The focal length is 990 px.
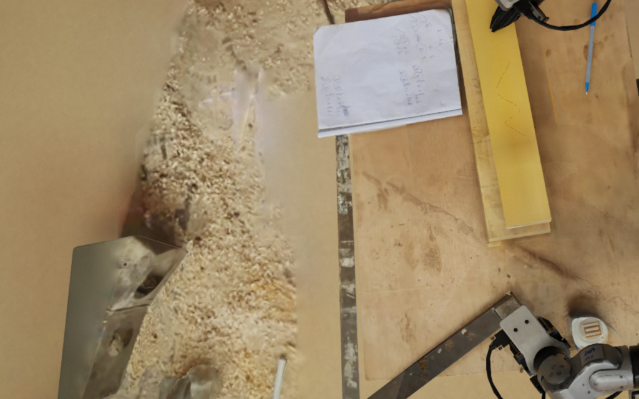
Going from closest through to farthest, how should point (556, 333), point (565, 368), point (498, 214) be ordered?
point (565, 368), point (556, 333), point (498, 214)

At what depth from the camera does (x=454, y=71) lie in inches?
63.50

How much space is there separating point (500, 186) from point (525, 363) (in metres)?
0.270

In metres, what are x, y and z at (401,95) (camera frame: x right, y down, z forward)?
(0.134, -0.171, 1.625)

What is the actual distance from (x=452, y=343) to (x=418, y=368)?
2.58 inches

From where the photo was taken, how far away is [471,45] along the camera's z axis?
1595mm

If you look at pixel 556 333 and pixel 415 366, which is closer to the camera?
pixel 556 333

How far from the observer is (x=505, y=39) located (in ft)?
5.103

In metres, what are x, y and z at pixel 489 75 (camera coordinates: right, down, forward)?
(0.265, -0.193, 1.551)

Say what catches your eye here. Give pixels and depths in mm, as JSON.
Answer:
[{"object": "white tape measure", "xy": [585, 328], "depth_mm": 1496}, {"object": "yellow wooden plank", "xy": [502, 93], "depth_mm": 1543}, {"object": "pen", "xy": [592, 35], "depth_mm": 1582}, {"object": "open white notebook", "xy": [371, 75], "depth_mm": 1640}, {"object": "dark steel try square", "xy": [490, 322], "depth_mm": 1546}]

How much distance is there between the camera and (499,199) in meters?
1.549

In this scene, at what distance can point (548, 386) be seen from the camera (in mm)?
1357

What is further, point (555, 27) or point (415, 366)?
point (415, 366)

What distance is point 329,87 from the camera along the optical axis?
1.650 m

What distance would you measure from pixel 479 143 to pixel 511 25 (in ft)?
0.628

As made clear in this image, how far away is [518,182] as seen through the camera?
4.978 ft

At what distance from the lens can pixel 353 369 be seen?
158.8 cm

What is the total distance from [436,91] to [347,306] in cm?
37.7
